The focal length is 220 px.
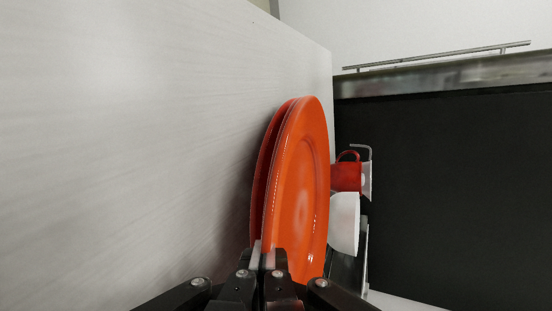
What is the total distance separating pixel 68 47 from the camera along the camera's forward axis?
8.3 cm

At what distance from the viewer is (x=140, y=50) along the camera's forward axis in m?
0.109

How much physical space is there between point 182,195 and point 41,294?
0.220ft

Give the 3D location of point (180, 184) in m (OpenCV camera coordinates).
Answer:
(-0.059, 0.018, 0.132)

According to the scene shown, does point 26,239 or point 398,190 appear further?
point 398,190

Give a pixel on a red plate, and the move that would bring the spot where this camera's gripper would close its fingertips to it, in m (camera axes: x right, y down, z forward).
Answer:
[290,203], offset (0.022, -0.018, 0.071)

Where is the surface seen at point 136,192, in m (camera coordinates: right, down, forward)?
(-0.070, 0.019, 0.108)

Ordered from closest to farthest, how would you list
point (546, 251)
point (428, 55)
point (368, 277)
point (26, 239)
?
1. point (26, 239)
2. point (546, 251)
3. point (368, 277)
4. point (428, 55)

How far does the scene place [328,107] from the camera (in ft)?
1.717

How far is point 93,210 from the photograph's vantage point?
92mm

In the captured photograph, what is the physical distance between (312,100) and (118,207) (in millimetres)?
175

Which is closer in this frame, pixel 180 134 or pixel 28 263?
pixel 28 263

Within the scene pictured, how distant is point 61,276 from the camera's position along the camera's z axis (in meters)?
0.082

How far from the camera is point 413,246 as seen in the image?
0.665 meters

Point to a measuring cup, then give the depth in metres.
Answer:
(365, 183), 0.485 metres

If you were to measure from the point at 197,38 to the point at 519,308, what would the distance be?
0.991m

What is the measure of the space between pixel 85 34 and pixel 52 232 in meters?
0.079

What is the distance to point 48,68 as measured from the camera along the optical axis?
3.09 inches

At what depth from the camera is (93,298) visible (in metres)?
0.092
